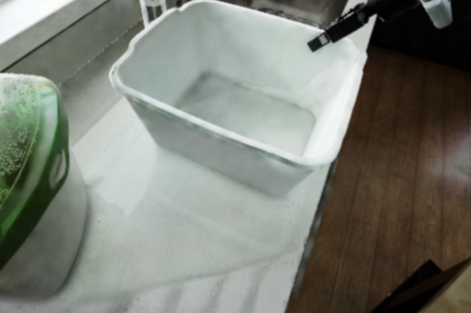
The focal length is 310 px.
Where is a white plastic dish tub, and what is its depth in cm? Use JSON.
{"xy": [283, 103], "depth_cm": 69.3}
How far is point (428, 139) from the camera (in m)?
1.799
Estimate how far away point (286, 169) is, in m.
0.420
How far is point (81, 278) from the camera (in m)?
0.455
